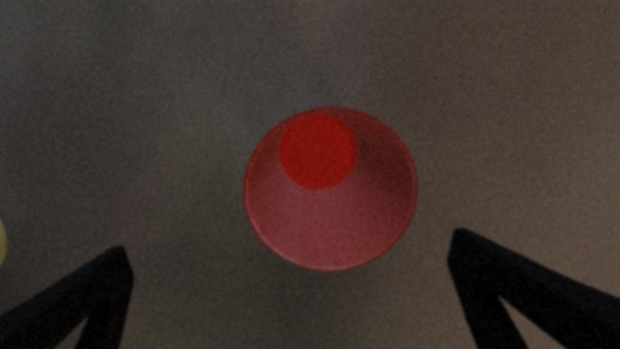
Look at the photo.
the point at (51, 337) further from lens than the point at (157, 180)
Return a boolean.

false

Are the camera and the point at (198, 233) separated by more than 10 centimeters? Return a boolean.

true

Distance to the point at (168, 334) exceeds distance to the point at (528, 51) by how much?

roughly 4.5 centimeters

